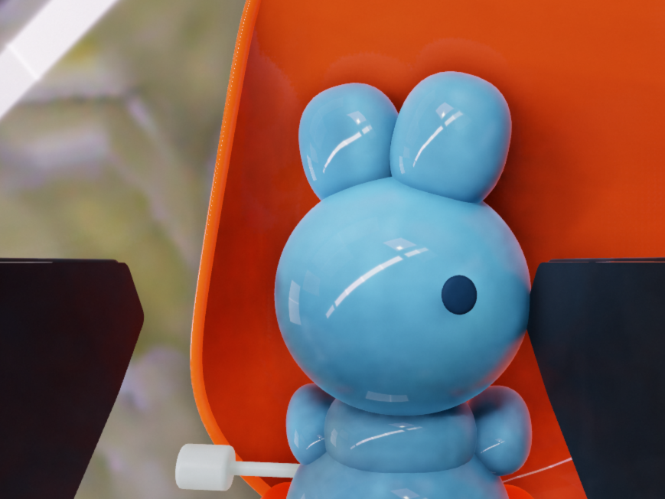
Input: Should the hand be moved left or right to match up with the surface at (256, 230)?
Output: Left
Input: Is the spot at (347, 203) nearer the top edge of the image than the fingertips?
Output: Yes
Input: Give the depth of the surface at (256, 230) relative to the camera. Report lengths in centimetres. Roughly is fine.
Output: Around 11cm
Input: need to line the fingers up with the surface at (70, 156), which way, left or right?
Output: Left
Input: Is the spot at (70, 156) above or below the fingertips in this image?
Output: Above
